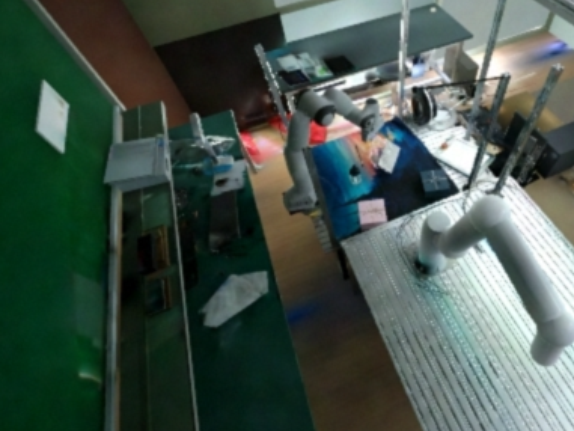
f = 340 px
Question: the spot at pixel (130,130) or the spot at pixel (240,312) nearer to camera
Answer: spot at pixel (240,312)

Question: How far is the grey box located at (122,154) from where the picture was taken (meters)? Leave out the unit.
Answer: 2.08

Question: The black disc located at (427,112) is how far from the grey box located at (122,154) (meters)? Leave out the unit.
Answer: 1.81

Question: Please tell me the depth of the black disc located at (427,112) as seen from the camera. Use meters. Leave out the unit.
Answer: 2.02

